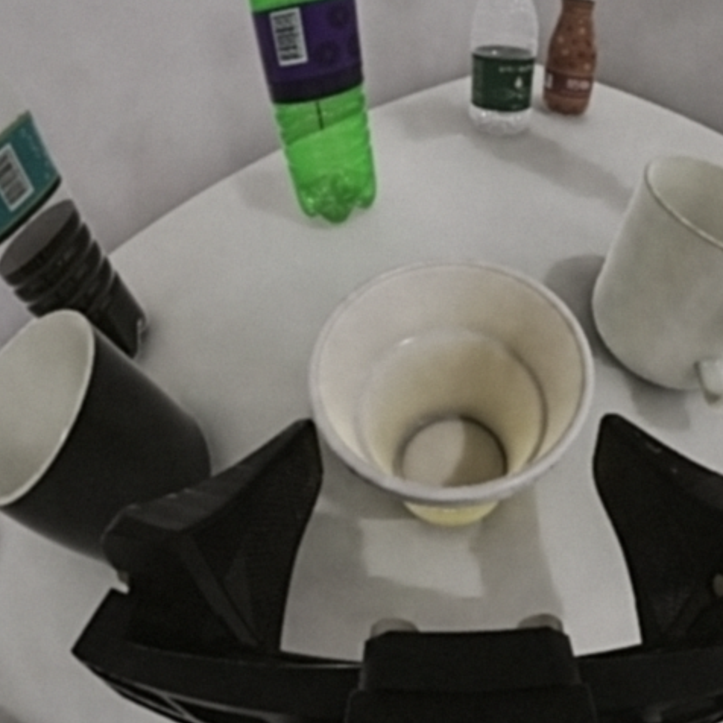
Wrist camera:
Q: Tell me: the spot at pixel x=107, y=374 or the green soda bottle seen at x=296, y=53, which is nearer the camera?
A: the spot at pixel x=107, y=374
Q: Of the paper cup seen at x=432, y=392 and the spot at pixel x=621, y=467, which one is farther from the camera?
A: the paper cup seen at x=432, y=392
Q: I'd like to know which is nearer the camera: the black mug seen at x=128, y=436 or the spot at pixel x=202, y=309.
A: the black mug seen at x=128, y=436
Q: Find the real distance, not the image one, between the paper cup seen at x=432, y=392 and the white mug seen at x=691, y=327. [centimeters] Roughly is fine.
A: 12cm
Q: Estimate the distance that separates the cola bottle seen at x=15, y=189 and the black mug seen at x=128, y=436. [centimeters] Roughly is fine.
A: 13cm
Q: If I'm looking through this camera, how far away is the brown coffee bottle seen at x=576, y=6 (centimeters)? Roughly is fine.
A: 25cm
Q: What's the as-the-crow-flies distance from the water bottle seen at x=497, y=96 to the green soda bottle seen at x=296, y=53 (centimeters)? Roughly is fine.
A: 21cm
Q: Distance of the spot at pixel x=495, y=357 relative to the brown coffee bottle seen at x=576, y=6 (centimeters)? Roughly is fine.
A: 39cm
